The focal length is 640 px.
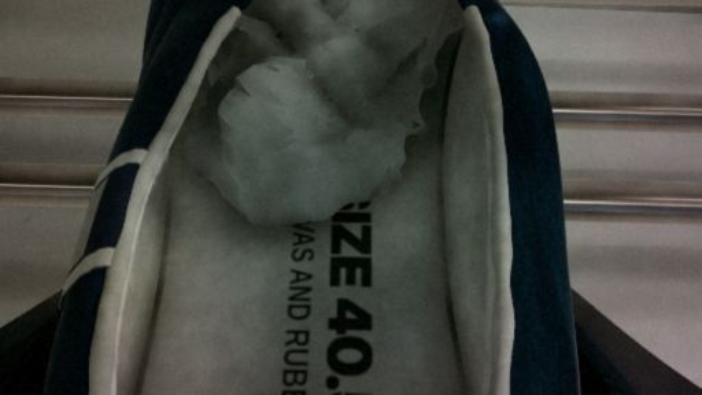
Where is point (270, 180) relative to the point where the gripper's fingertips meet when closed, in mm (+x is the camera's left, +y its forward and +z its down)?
(8, 8, -25)

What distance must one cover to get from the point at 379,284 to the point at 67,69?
0.243m

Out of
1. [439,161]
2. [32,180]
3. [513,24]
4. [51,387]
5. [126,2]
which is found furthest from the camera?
[126,2]

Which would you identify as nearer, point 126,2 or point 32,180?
point 32,180

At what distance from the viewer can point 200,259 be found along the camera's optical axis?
0.413ft

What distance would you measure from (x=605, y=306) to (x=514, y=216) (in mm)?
173

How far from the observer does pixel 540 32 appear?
32.0 cm

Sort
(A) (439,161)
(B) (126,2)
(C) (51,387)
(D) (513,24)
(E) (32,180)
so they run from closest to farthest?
1. (C) (51,387)
2. (D) (513,24)
3. (A) (439,161)
4. (E) (32,180)
5. (B) (126,2)

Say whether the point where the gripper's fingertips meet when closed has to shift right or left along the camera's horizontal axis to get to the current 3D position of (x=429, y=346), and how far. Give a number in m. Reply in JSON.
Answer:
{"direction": "right", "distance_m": 0.021}

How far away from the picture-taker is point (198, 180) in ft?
0.449

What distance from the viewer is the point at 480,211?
111mm

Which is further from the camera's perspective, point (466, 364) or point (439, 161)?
point (439, 161)

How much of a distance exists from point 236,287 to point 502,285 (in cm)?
6.3

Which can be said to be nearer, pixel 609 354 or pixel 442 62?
pixel 609 354

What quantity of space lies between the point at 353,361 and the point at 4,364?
0.056 metres

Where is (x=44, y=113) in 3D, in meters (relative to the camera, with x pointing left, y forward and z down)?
(0.095, 0.198, -0.026)

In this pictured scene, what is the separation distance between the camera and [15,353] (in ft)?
0.275

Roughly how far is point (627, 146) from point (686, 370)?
10.0cm

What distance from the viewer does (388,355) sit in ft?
0.377

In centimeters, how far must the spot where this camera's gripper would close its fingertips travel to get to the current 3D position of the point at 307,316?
0.6

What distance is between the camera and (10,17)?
1.070 ft

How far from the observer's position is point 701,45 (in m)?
0.314

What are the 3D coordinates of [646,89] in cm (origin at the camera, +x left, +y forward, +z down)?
(-13.8, 29.8, -5.0)

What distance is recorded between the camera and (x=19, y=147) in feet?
0.912

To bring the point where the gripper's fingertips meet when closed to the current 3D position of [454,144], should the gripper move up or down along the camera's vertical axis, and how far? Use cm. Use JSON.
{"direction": "up", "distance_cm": 3.3}

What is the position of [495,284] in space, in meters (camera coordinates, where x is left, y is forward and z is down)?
(-0.017, 0.075, 0.010)

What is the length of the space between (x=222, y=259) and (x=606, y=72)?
0.242m
